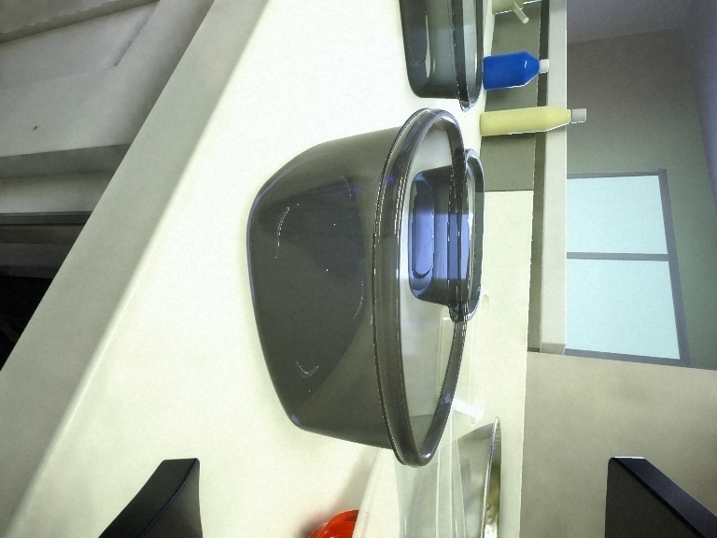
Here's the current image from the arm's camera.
Input: Depth of the oblong container @ (434, 58) from the viewer (mm)? Digits only.
Output: 367
Input: Looking at this photo, what's the depth of the pale yellow bottle @ (491, 125) (mm)? Digits only.
Output: 882
Input: What depth does the camera see the dark grey container @ (343, 373) at (mm)? Digits only.
Output: 167
Input: I'd like the distance from the camera to the surface at (659, 503). Answer in mm. Digits only.
Output: 74
Input: Now determine: the surface at (234, 492) or the surface at (96, 522), which is farther from the camera?
Output: surface at (234, 492)
Input: I'd like the distance from the camera to the surface at (413, 100). Answer in mm. Digits only.
Output: 418
